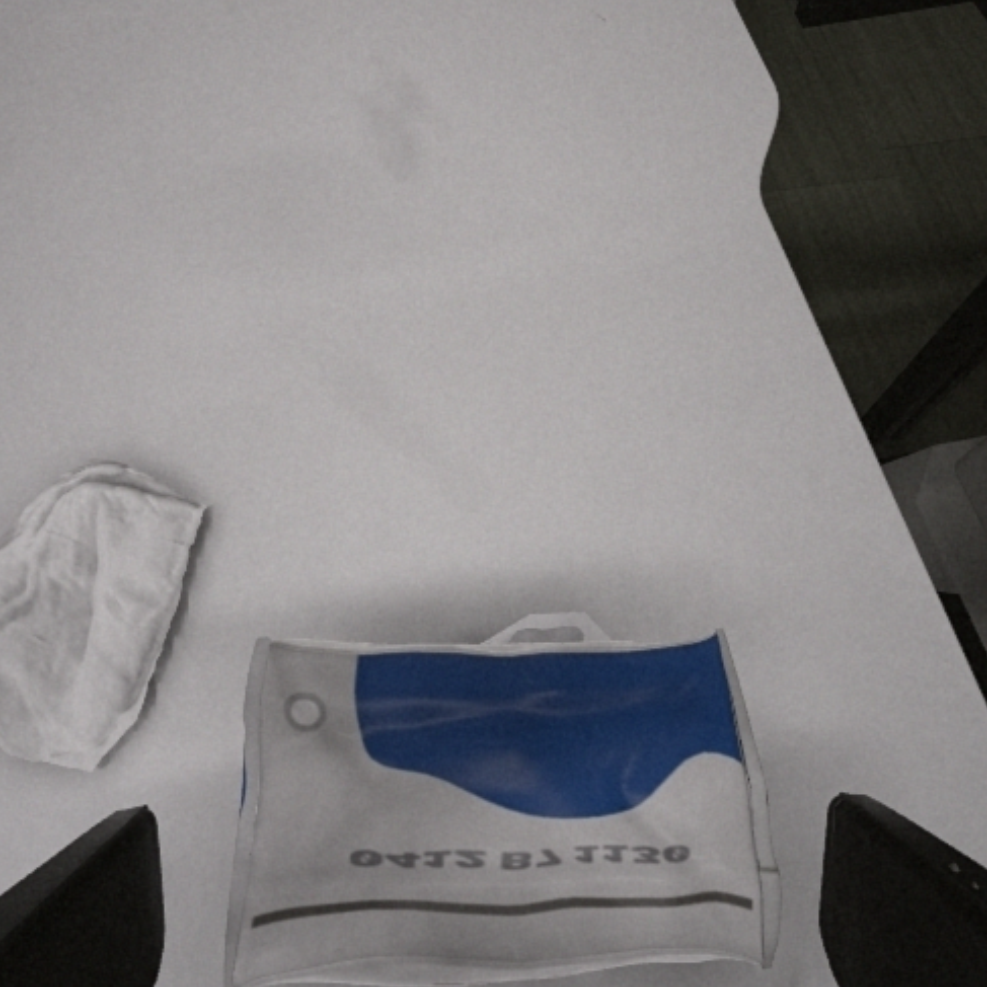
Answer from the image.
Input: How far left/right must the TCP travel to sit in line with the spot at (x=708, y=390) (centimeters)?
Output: Right 7.1 centimetres
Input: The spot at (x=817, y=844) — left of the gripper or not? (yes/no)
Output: No
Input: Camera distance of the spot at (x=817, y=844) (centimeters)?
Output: About 19.6 centimetres
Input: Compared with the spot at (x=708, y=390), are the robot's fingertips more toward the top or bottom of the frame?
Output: Bottom
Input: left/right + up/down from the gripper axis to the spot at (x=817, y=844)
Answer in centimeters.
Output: Right 8.2 centimetres / down 5.5 centimetres
